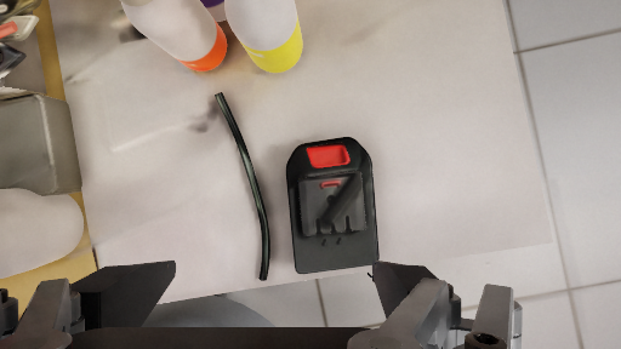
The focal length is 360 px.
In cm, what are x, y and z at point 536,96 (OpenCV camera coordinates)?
(38.4, -13.3, 61.8)

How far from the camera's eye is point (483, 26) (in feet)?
1.078

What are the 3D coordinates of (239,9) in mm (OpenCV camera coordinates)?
(-44, -103, 226)

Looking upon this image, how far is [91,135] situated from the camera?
1.146ft

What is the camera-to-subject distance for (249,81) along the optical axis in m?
0.341

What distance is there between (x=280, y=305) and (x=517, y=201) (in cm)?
44.6

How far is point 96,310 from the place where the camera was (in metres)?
0.098

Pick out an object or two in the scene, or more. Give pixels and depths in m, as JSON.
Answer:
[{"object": "black flexible tube", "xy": [241, 144], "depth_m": 0.334}, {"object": "black drill battery", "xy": [340, 173], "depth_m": 0.295}]

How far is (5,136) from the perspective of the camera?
319mm

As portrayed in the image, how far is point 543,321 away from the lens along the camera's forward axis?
2.029ft

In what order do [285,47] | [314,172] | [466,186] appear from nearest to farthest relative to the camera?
[285,47] → [314,172] → [466,186]

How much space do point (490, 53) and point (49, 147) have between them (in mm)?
400

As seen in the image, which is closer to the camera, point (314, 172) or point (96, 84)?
point (314, 172)

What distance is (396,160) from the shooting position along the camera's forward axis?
333 millimetres

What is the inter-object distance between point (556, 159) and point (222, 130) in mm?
570

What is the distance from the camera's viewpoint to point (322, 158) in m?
0.299

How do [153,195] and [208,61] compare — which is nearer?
[208,61]

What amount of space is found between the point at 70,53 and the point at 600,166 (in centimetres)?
77.4
